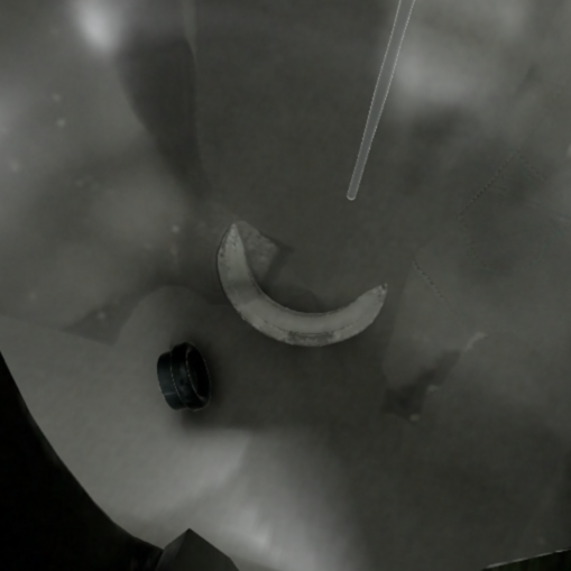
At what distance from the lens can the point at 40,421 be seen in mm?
185

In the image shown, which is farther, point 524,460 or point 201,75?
point 201,75

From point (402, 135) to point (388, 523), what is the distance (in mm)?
161

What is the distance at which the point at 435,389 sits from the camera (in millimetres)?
185

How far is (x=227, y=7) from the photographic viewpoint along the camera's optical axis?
19.8 centimetres

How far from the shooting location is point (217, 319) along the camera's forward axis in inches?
7.73

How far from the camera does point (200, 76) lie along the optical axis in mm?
205

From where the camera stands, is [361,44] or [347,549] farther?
[361,44]

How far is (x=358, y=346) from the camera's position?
192 millimetres

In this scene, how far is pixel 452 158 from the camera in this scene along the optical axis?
19.6 centimetres

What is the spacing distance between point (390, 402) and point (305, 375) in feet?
0.12

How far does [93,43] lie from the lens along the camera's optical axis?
0.20 m

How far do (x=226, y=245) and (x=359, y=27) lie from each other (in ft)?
0.35

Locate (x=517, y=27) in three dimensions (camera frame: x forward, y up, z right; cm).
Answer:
(17.7, 9.9, 9.0)

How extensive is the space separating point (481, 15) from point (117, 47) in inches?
5.84

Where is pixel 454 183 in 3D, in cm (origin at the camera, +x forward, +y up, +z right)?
(19.6, 4.4, 7.3)
